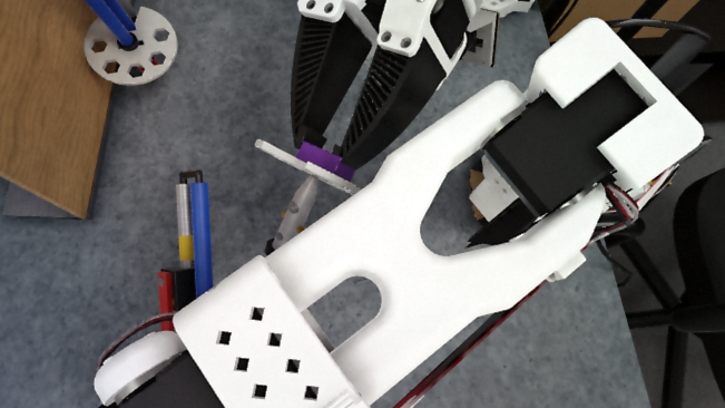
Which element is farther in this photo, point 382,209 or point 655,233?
point 655,233

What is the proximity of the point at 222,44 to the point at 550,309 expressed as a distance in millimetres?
363

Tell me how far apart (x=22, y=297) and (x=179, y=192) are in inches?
7.02

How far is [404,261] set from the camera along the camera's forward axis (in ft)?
0.431

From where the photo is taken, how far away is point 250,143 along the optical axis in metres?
0.383

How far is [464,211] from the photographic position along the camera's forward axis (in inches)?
14.82

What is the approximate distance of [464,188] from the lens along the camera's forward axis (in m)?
0.383

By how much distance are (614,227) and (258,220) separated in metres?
0.259

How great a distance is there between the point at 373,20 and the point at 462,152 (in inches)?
3.69

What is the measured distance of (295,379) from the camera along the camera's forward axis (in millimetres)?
114

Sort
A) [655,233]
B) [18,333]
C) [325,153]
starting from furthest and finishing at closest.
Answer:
[655,233]
[18,333]
[325,153]

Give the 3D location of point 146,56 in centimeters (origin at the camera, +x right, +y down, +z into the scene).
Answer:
(-15.8, -10.8, 34.2)

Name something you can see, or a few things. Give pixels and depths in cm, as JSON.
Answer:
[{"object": "white disc", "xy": [307, 153], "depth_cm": 20.6}]

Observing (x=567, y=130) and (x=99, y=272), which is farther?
(x=99, y=272)

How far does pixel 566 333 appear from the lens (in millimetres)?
349

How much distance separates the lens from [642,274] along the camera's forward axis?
104.2 cm

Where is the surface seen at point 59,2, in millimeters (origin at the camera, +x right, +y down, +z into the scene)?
(-200, -133, 311)

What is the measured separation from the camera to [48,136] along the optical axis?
0.302 m
